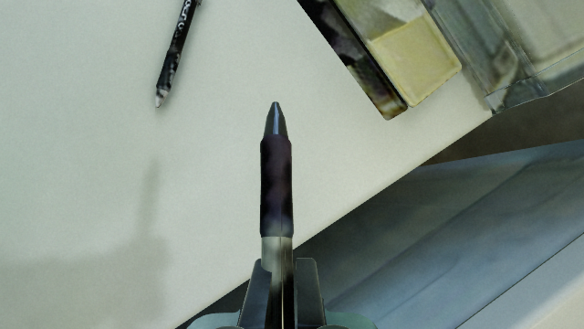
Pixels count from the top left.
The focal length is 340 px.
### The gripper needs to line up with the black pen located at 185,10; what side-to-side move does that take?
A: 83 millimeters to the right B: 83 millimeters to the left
B

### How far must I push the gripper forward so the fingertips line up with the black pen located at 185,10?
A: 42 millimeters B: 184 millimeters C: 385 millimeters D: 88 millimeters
B

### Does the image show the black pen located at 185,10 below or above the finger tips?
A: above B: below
A

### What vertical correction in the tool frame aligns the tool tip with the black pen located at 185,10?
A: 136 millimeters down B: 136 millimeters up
B

